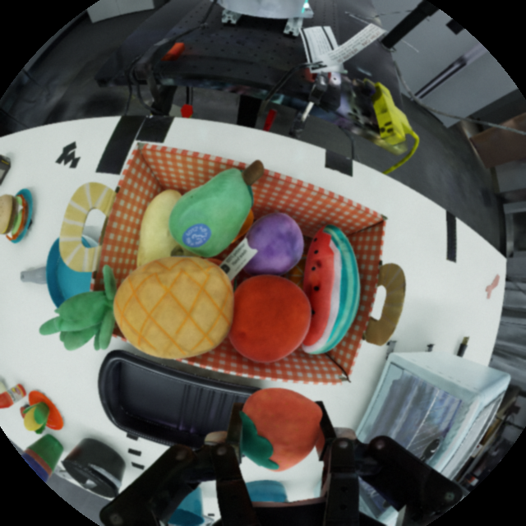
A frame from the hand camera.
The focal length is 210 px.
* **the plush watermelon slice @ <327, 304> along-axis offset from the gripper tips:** 64 mm
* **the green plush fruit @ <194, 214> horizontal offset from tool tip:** left: 61 mm
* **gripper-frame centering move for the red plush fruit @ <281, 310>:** right: 4 mm and up: 62 mm
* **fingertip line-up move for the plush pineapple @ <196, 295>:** left: 53 mm and up: 77 mm
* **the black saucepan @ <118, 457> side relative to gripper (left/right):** left
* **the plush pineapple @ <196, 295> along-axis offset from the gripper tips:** 19 mm
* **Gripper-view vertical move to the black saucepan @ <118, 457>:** down
